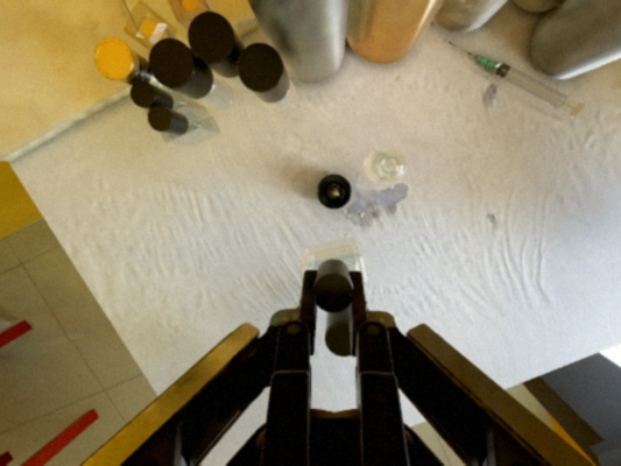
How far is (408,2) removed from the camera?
18.5 cm

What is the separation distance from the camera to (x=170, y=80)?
8.86 inches

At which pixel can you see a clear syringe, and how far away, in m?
(557, 100), 0.279 m

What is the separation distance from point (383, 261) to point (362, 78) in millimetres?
187

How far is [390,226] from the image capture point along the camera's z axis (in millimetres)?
326

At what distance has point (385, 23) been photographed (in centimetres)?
21.6

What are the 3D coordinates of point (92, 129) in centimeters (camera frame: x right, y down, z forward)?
(-22.0, -10.5, 33.1)

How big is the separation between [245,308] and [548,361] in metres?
0.353

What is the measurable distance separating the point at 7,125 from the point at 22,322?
4.501 ft

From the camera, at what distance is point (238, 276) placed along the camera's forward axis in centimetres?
35.0

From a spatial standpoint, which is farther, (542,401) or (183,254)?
(542,401)

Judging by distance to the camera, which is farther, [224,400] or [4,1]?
[4,1]

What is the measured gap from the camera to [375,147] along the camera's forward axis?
312 millimetres

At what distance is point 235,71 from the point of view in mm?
245

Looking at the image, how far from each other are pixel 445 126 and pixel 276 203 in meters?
0.189

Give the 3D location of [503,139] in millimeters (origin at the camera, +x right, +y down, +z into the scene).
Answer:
(195, -95, 300)

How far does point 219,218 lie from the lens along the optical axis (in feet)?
1.111

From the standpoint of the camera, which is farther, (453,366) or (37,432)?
(37,432)
